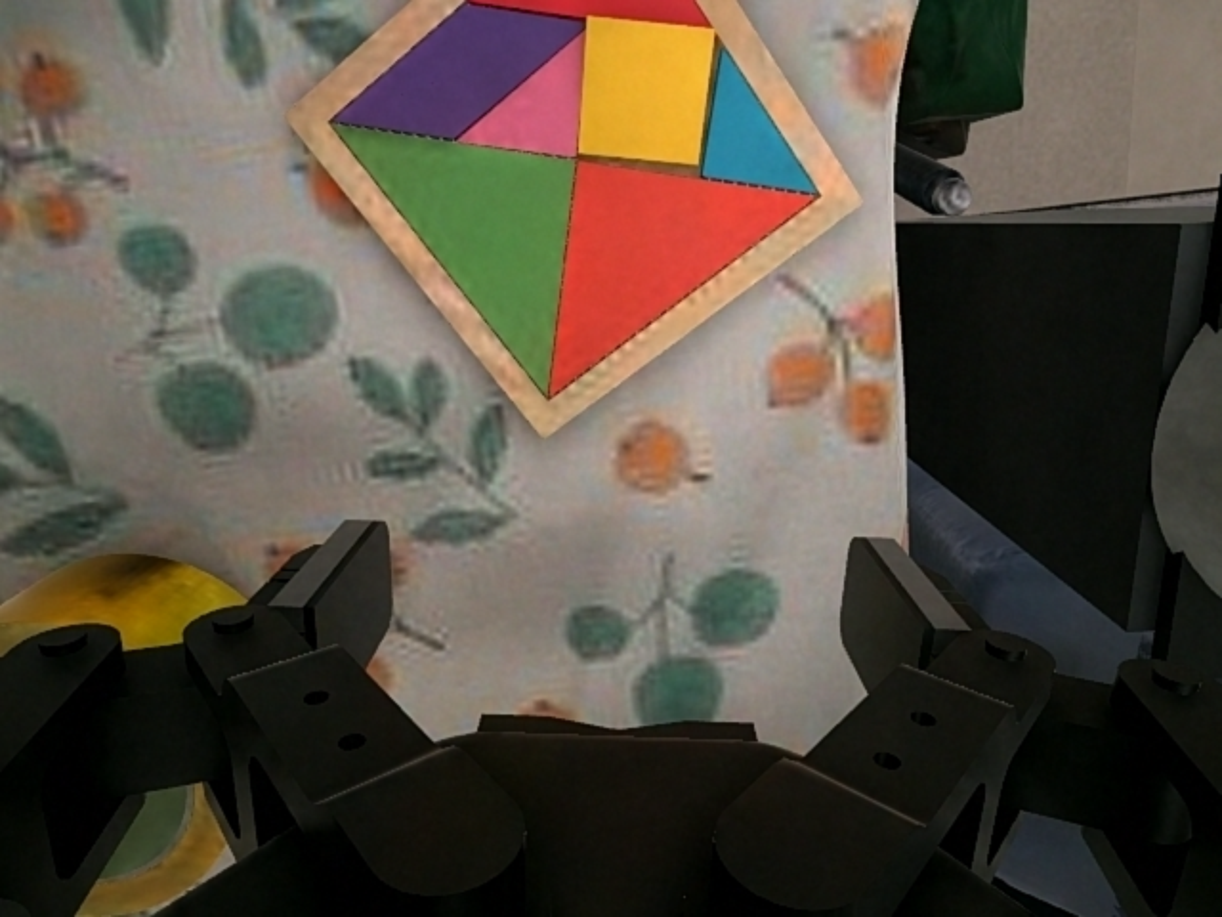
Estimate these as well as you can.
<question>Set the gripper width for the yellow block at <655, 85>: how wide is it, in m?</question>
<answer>0.035 m</answer>
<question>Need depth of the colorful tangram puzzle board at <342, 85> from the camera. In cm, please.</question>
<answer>22.7 cm</answer>
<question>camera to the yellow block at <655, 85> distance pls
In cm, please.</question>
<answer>22.4 cm</answer>
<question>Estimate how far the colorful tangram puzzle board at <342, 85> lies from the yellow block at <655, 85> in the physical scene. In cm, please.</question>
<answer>8.8 cm</answer>
